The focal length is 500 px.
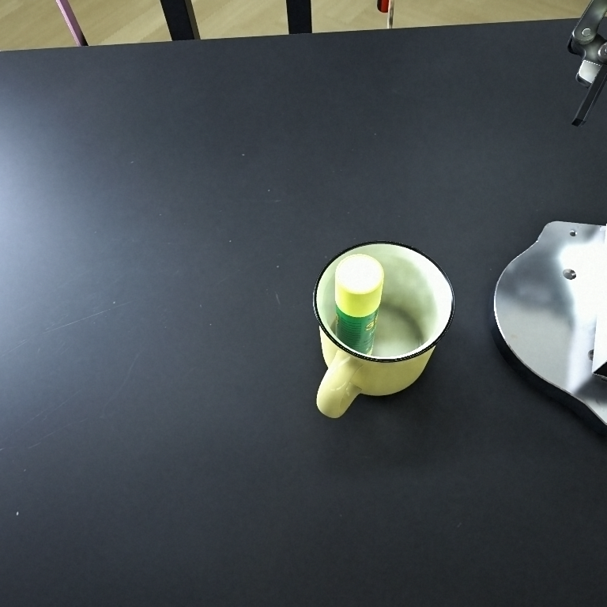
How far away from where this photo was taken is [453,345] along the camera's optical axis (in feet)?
1.36

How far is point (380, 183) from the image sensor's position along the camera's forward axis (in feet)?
1.66

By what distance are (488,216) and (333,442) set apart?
26.2 centimetres

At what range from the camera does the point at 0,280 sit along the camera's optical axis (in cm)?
47.3

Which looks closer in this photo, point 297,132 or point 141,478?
point 141,478

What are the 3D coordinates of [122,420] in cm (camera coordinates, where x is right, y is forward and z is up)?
(-14.5, 39.9, -9.4)

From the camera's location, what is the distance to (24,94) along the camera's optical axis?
608 mm

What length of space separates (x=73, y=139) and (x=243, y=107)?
0.20m

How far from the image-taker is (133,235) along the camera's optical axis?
0.49 metres

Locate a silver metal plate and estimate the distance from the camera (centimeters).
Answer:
(557, 341), 39.0 centimeters

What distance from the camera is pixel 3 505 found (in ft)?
1.22

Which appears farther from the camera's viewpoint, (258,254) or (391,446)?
(258,254)

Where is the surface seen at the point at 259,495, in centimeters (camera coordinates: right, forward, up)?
(-3.2, 36.5, -14.0)

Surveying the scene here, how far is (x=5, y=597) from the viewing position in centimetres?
34.2

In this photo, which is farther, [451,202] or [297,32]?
[297,32]

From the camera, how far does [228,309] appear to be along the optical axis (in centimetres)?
44.4

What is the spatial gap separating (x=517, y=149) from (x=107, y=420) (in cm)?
47.0

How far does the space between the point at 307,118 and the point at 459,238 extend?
222mm
